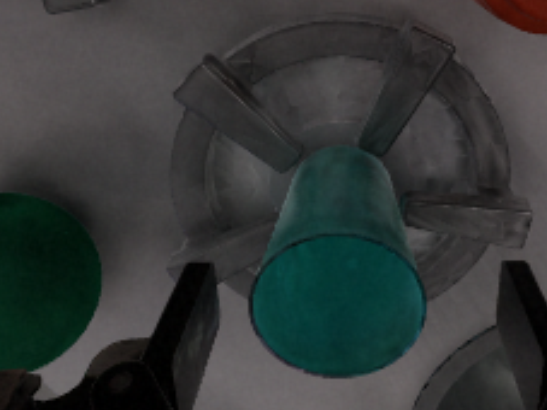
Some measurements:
**Question:** From the camera, how far is the teal cup at (360,273) (cm)? Just the number.
**Answer:** 20.4

**Question:** Which has the larger distance to the camera, the point at (104,13) or the point at (292,203)?
**Answer:** point at (104,13)

**Question:** How distant is the point at (121,379) from the teal cup at (360,273) (cm)? Just the number.
**Answer:** 10.0

**Question:** Next, the distance between the point at (292,203) and the point at (516,49). Measure in cm. Just the number.
**Answer:** 10.2

**Question:** Length of the straight line joining the point at (25,18) and the point at (104,13) (cm)? Just the number.
**Answer:** 2.9

**Question:** Would you say the point at (516,49) is behind the point at (75,104), depth-wise, from the camera's view? Yes or no?
**Answer:** No.

**Question:** how far away is the point at (25,18) from the camera in this shot
Measure in cm. Just the number.
**Answer:** 21.3

**Question:** how about the point at (121,379), is it farther than 24 cm from the camera
Yes or no?
**Answer:** No.

